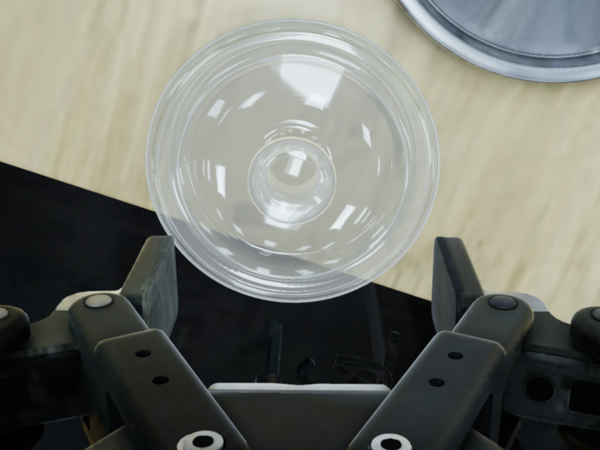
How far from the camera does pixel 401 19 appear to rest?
24.4cm

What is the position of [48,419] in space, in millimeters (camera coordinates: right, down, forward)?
(-48, 37, 154)

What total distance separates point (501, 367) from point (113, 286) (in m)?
1.009

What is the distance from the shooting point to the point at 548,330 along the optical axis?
15.5cm

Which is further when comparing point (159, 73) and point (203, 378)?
point (203, 378)

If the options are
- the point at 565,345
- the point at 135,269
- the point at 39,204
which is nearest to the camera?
the point at 565,345

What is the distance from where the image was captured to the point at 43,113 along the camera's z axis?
0.256m

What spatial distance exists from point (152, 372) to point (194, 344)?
3.354 ft

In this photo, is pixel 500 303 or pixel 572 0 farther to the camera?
pixel 572 0

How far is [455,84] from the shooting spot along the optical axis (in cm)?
25.0

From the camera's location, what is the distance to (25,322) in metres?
0.150

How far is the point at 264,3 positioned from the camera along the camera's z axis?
0.243 meters

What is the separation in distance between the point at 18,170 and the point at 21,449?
0.948m

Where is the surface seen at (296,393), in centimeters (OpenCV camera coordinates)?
(-0.1, 2.7, 12.9)

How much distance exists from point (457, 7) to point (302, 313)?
2.922ft

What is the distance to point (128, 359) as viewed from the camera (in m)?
0.128

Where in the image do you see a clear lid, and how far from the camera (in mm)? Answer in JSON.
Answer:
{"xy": [286, 203], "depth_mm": 234}

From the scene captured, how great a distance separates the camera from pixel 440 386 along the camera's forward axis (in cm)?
12.2
